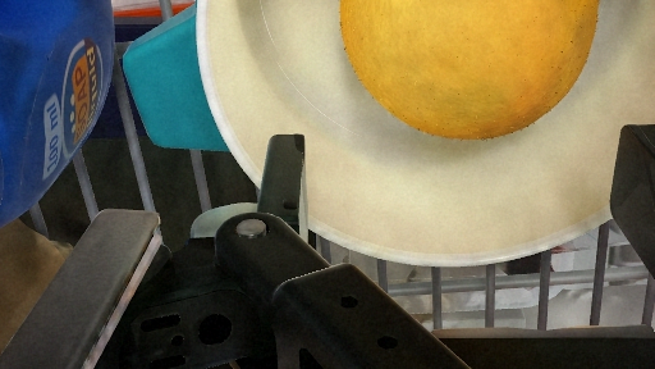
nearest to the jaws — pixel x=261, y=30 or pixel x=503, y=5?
Pretty sure it's pixel x=503, y=5.
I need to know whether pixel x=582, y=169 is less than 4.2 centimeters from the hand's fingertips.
no
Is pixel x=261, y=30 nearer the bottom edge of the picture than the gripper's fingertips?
No.
